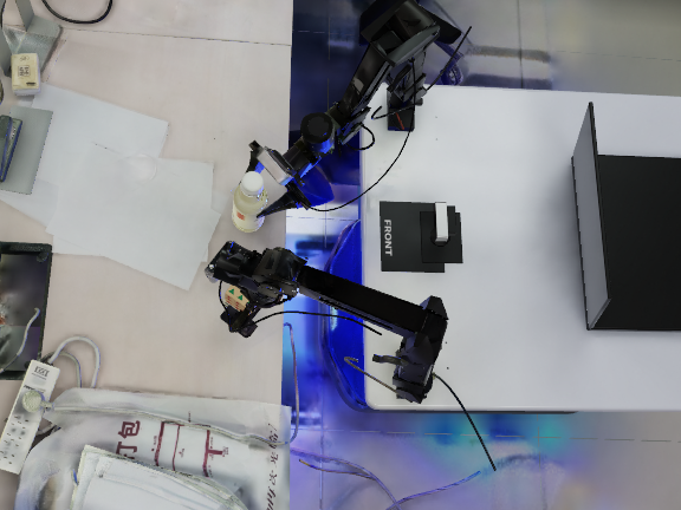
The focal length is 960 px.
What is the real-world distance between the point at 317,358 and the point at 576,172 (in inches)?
37.06

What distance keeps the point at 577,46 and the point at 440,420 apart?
1.264 meters

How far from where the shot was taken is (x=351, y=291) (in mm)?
1420

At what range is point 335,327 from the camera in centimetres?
250.5

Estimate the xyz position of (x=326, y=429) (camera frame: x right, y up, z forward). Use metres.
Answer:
(-0.036, -0.465, 2.558)

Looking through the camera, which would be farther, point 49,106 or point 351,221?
point 351,221

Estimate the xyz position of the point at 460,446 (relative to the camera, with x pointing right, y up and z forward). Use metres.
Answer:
(0.323, -0.518, 2.593)

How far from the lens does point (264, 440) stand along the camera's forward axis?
1777 millimetres

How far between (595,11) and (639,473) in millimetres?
1436

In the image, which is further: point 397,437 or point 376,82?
point 397,437

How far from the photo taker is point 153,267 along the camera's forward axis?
185.8 centimetres

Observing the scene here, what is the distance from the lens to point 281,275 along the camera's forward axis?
1.417 metres

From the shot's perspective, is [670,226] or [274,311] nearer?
[274,311]

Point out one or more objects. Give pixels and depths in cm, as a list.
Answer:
- white paper sheets (106, 177): 189.9 cm
- stapler (4, 156): 184.7 cm
- clear plastic bottle (244, 221): 183.5 cm

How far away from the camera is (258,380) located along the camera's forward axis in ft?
5.985

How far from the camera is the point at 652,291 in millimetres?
1965

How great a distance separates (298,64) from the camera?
112.69 inches

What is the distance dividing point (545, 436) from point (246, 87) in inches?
51.16
